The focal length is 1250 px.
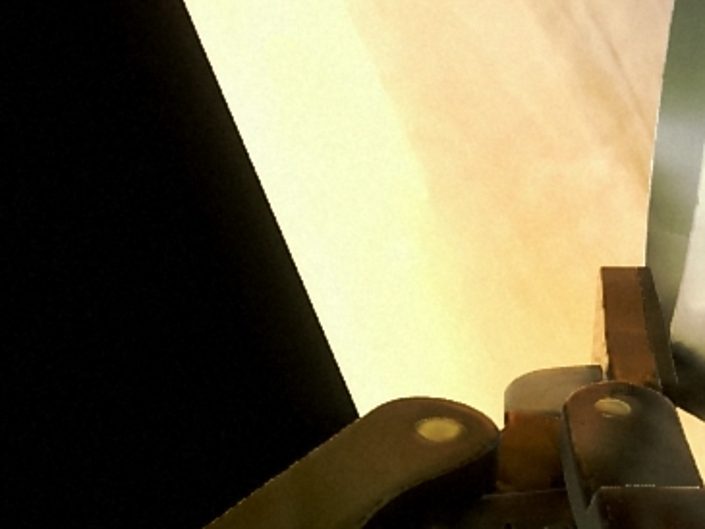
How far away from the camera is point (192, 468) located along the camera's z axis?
0.710 m

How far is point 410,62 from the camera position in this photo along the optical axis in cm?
37.8

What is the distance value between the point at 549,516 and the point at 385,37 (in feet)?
0.916

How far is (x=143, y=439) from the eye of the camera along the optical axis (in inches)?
27.41

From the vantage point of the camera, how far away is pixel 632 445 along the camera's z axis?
0.382ft

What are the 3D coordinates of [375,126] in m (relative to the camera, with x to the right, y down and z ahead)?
(0.007, -0.043, 0.392)

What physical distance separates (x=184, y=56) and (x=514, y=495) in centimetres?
73.2

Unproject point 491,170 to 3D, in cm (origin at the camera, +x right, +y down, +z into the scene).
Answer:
(4.0, -2.7, 35.7)

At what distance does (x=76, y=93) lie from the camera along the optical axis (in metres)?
0.754

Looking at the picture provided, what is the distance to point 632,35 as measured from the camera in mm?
315

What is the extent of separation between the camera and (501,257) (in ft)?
1.175

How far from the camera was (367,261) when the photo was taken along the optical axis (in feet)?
1.318

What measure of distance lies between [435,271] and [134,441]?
1.170ft

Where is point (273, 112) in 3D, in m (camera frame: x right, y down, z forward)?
(-0.027, -0.052, 0.430)

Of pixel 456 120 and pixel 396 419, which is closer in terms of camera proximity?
pixel 396 419

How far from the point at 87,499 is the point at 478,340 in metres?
0.360

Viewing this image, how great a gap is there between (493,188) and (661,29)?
0.236 feet

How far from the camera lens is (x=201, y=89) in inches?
31.95

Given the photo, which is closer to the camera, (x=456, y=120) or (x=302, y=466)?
(x=302, y=466)

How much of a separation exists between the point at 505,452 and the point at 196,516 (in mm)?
600
